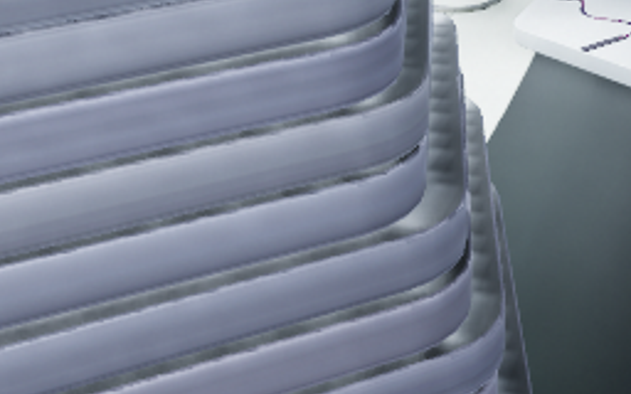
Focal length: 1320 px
Who is nearer to the camera, the point at column 513, row 13 or the point at column 521, row 301?
Answer:
The point at column 521, row 301
Is the point at column 543, row 267 at less than 20 in from the camera?
Answer:
No
Compute the depth of the point at column 422, row 60 in camera coordinates. (in inches)
Answer:
11.2 in
Please tell me the depth of the point at column 168, row 331 as seen from the camera. (in inches)
Answer:
9.9 in
Depth of the point at column 395, row 50 from the viewer in inches?
Answer:
10.6 in
